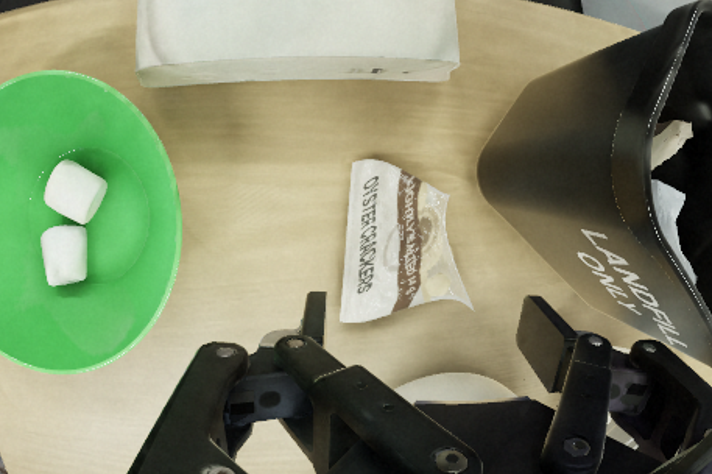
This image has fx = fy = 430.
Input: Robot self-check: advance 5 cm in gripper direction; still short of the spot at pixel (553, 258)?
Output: Yes
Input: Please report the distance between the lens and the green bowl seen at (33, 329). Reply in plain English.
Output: 21.2 cm.
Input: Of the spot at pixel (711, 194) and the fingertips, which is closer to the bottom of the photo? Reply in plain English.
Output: The fingertips are nearer the bottom of the photo than the spot at pixel (711, 194).
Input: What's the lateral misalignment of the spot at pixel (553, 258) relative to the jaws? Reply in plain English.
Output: 10.1 cm right, approximately.
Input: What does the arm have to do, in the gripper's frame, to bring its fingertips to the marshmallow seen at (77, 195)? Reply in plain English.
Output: Roughly 18.4 cm left, 3.5 cm up and 5.5 cm forward.
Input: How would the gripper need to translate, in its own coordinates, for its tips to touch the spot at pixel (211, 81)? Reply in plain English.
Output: 11.3 cm left, 9.6 cm up and 10.0 cm forward.
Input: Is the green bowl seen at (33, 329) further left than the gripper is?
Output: Yes
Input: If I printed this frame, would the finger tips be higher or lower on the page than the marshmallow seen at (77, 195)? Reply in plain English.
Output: The finger tips are lower in the frame.
